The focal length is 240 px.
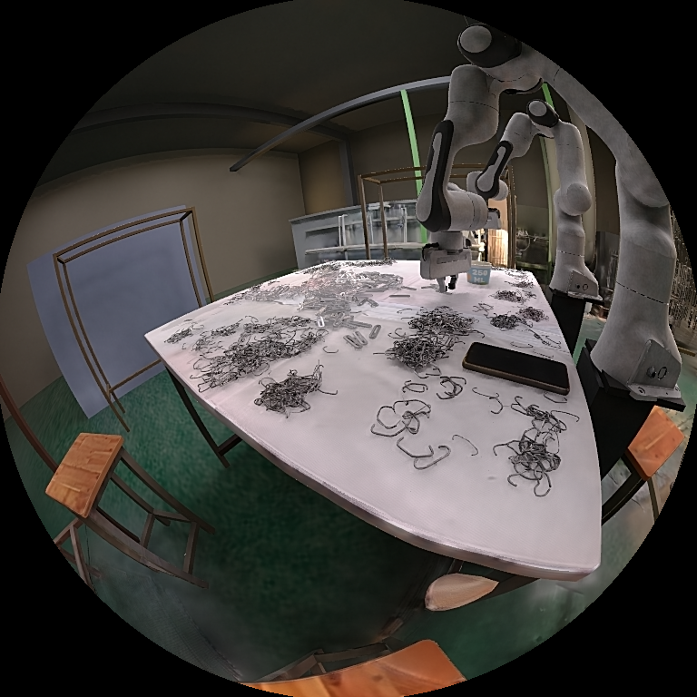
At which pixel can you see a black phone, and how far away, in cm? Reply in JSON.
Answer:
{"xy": [484, 359], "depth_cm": 31.7}

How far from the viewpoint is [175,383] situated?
817 mm

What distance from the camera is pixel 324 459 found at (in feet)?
0.72

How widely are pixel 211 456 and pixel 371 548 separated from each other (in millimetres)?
986

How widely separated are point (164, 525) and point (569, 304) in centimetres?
193.3

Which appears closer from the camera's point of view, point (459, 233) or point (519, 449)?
point (519, 449)

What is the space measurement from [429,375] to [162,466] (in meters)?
1.59

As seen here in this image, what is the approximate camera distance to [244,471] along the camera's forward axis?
1.06m

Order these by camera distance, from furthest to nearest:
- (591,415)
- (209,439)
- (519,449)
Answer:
1. (209,439)
2. (591,415)
3. (519,449)

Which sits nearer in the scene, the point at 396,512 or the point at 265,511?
the point at 396,512

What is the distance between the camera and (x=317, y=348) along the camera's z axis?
43.4cm

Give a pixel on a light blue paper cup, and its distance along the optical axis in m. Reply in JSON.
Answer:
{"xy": [481, 269], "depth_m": 0.689}

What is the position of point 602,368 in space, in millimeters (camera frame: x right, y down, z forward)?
(407, 31, 236)

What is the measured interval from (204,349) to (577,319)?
3.763ft

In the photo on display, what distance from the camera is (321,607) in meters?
0.48

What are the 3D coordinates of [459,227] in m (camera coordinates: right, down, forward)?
(0.244, -0.266, 0.449)

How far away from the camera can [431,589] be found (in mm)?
107

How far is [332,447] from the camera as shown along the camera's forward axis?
23.3 cm

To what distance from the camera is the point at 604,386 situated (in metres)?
0.22
